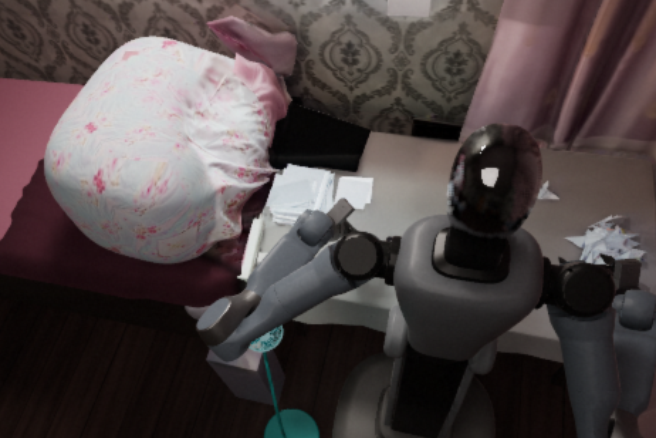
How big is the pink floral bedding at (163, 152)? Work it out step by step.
Real size ≈ 70.1 cm
Edges: (134, 257), (194, 46)
Apparent size = sqrt((194 - 134)^2 + (257 - 46)^2) = 219 px
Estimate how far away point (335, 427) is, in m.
1.891
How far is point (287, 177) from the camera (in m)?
1.778
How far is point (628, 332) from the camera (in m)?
1.089
